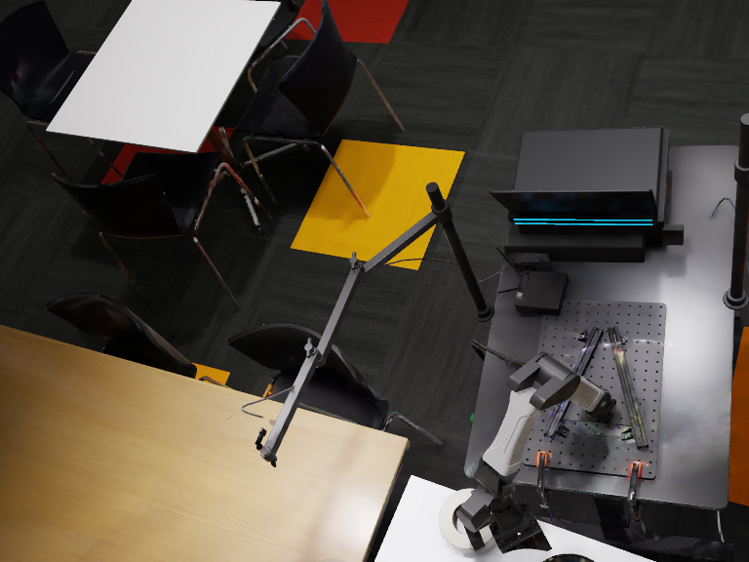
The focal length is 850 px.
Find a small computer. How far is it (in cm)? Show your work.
Pixel: (540, 297)
Edges: (517, 289), (564, 294)
Apparent size = √((564 - 517)² + (294 - 289)²) = 47 px
Real size ≈ 12.3 cm
Distance = focal length · real size / apparent size = 850 · 12.3 / 47 = 222.4 cm
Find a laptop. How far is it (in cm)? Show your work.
Pixel: (618, 173)
Edges: (514, 176), (660, 176)
Apparent size = 660 - 514 = 146 px
Real size ≈ 37.0 cm
Distance = focal length · real size / apparent size = 850 · 37.0 / 146 = 215.4 cm
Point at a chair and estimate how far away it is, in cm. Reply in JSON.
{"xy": [154, 212], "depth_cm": 314.8}
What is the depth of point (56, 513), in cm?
245.3
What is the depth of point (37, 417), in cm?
266.1
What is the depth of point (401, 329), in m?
3.293
